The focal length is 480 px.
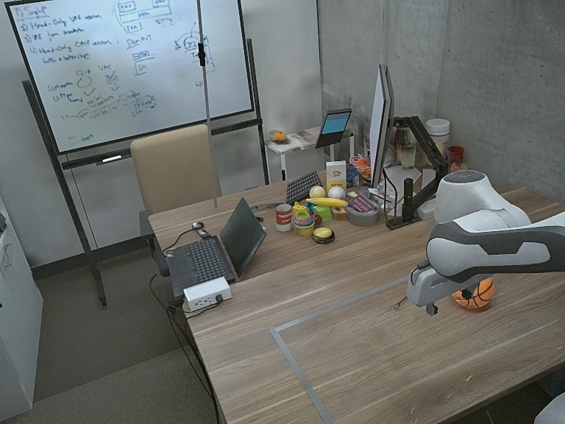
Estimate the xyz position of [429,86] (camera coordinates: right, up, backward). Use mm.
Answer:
(736, 629, -2428)

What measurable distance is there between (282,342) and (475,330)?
1.770 feet

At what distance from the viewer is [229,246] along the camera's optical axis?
185.8 cm

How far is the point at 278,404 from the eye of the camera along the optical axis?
3.911 ft

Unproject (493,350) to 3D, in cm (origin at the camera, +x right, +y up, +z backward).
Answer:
(55.7, -36.7, -128.2)

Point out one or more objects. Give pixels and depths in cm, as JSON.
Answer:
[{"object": "white box", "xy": [207, 299], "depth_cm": 152.4}]

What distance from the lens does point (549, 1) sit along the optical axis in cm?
173.2

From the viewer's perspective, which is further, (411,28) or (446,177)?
(411,28)

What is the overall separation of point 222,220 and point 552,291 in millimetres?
1282

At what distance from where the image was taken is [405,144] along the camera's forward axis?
2.37 meters

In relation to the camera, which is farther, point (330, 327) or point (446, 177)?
point (330, 327)

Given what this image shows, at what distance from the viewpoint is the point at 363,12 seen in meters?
2.81

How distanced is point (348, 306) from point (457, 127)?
1262 mm

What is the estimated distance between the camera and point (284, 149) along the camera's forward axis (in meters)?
3.02

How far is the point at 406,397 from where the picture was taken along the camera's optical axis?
1179 mm

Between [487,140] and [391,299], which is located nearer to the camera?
[391,299]

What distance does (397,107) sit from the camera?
2.73 m

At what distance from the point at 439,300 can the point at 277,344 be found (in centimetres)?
51.2
